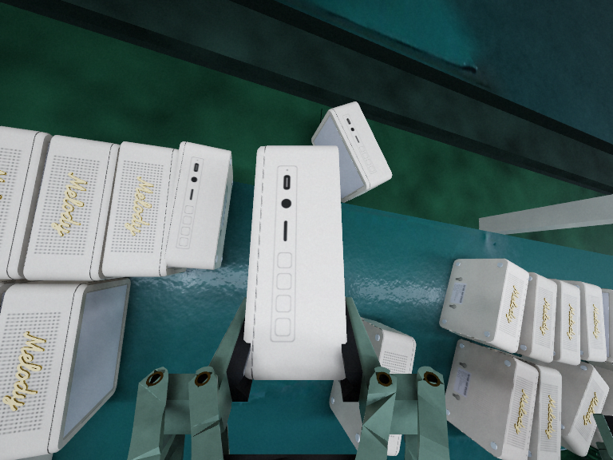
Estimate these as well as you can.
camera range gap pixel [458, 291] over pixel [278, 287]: 30.1 cm
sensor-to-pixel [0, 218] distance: 19.4 cm
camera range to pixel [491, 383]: 35.9 cm
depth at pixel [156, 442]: 7.2 cm
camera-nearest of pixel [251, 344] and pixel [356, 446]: Pixel [251, 344]
